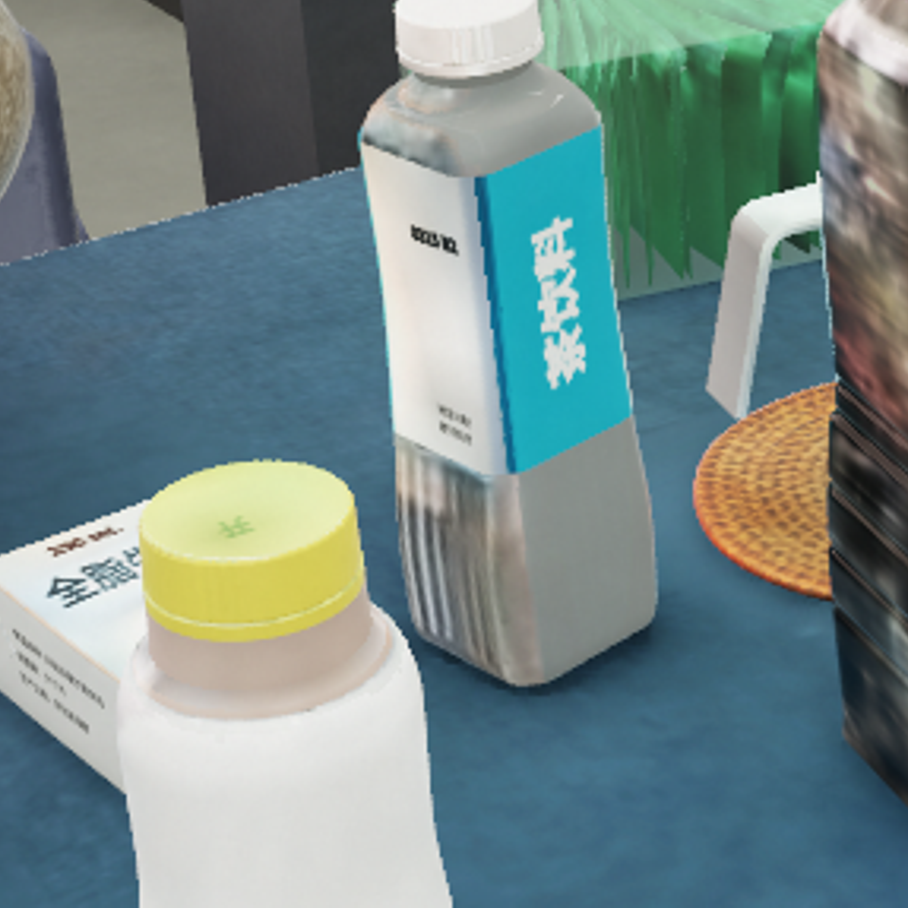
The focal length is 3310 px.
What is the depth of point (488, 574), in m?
0.93
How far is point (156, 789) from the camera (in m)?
0.59
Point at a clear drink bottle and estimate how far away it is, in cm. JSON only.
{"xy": [498, 425], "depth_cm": 91.2}
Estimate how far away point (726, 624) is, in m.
0.98
